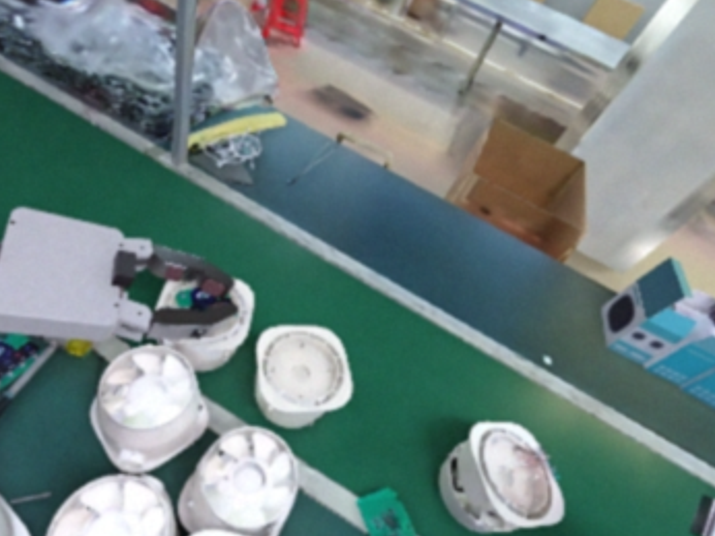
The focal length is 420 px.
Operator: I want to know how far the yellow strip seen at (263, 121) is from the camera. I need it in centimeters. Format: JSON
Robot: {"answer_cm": 116.5}
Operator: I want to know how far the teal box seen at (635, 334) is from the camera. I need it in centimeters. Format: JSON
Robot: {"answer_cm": 99.7}
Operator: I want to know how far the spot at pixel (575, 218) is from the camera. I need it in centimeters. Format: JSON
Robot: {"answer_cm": 156.2}
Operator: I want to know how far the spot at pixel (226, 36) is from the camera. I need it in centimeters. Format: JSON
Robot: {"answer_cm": 103.1}
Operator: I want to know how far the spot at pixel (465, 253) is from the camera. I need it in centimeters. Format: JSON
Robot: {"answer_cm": 110.7}
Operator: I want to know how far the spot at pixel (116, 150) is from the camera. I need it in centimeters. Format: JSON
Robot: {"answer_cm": 92.8}
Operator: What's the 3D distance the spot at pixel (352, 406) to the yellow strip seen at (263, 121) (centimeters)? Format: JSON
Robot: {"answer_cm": 82.9}
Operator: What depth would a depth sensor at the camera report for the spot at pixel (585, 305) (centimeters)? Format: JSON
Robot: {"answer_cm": 113.1}
